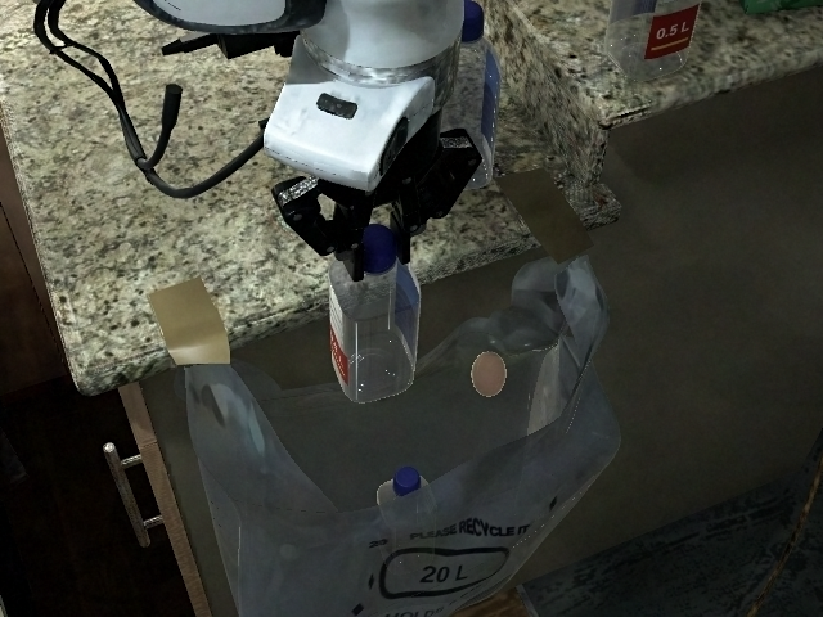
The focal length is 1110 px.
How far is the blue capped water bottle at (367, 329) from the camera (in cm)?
88.6
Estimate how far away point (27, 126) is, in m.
1.073
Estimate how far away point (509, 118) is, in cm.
108.8
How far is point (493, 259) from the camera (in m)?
1.003
